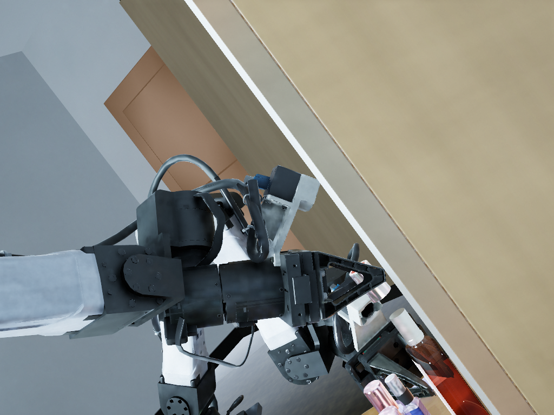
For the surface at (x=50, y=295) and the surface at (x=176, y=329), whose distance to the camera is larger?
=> the surface at (x=176, y=329)
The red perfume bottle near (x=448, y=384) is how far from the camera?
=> about 54.8 cm
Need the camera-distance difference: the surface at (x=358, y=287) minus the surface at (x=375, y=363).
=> about -9.6 cm
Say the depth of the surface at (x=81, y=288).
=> about 43.6 cm
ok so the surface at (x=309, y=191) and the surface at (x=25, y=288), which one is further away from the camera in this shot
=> the surface at (x=309, y=191)
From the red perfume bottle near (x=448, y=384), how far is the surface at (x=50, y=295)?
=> about 36.2 cm
